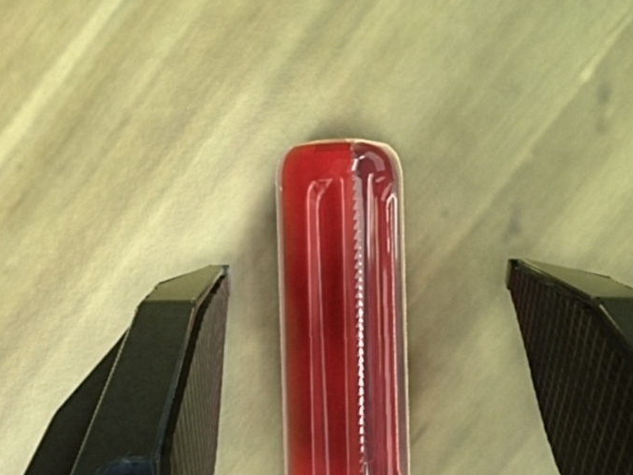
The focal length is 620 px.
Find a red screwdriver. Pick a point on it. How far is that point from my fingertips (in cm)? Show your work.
Where the fingertips would meet: pixel (361, 275), depth ≈ 10.8 cm
Red screwdriver: pixel (346, 365), depth ≈ 10.0 cm
Forward = object depth - fingertip depth = 10.0 - 10.8 = -0.8 cm
Right of the fingertips ≈ -0.3 cm
Down from the fingertips ≈ 1.4 cm
Distance = √(forward² + right² + down²) = √((-0.8)² + (-0.3)² + 1.4²) = 1.6 cm
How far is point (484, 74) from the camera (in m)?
0.12
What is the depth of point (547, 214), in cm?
12.1
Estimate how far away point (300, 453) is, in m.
0.10
